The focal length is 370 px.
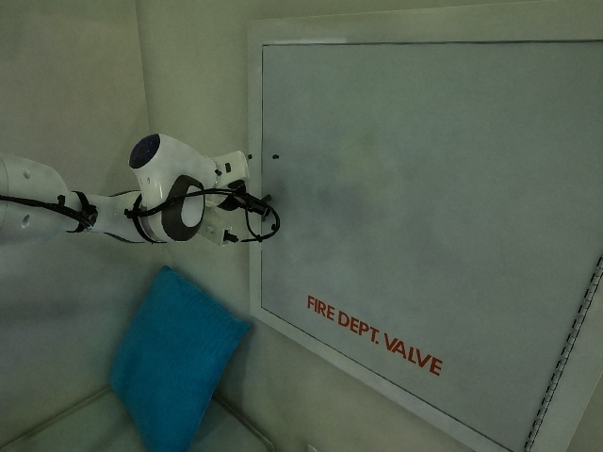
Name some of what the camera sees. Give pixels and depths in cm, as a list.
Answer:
- turquoise pillow (152, 365): 112.9 cm

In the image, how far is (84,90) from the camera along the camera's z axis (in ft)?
3.309

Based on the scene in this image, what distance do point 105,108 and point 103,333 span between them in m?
0.742

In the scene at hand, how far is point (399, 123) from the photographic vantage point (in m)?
0.628

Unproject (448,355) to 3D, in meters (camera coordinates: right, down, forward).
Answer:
(0.276, 0.242, 0.687)

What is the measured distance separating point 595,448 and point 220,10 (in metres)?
1.091

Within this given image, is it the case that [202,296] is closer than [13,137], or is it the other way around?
[13,137]

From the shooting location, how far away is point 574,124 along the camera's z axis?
478 mm

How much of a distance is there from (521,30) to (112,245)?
119.3cm

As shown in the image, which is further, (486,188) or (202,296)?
(202,296)

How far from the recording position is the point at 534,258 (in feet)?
1.805

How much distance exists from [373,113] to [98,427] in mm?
1246

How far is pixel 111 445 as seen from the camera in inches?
43.57

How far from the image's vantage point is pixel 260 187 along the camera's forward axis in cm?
89.8

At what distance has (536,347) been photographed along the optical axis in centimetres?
58.3

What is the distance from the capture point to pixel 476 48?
526 mm

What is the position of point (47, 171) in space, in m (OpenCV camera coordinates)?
(-0.304, -0.065, 0.439)

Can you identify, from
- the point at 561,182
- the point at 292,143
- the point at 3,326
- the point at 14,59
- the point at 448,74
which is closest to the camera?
the point at 561,182
